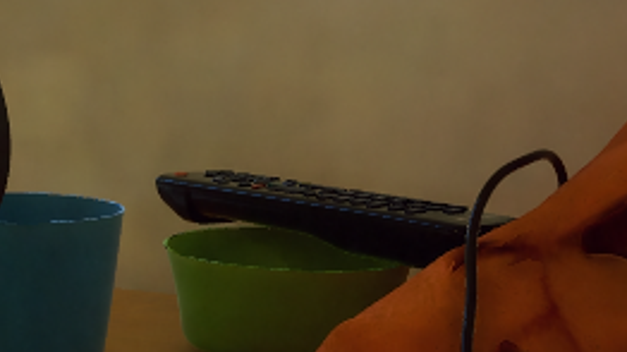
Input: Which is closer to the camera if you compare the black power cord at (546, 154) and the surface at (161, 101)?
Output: the black power cord at (546, 154)
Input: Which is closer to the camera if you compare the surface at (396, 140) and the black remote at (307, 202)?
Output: the black remote at (307, 202)
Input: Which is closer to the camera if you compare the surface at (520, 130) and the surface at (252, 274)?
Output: the surface at (252, 274)
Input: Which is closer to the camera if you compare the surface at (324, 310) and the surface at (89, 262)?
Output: the surface at (89, 262)
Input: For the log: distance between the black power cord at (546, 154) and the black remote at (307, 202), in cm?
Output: ~14.4 cm
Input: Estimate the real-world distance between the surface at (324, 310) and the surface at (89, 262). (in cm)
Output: ~14.7 cm
